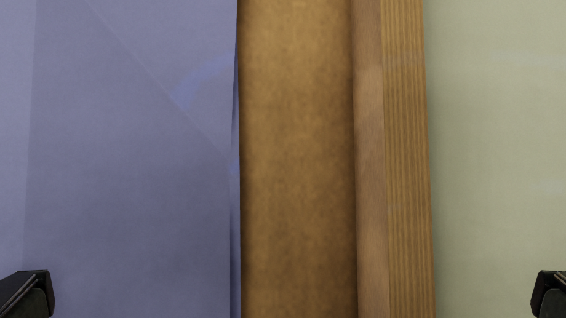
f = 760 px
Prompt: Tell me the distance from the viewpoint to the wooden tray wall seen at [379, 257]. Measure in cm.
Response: roughly 13.0 cm

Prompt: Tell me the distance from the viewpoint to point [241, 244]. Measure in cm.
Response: roughly 14.0 cm

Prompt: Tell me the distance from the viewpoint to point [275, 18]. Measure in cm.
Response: roughly 14.9 cm

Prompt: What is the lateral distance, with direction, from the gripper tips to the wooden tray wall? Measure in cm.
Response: right 1.7 cm

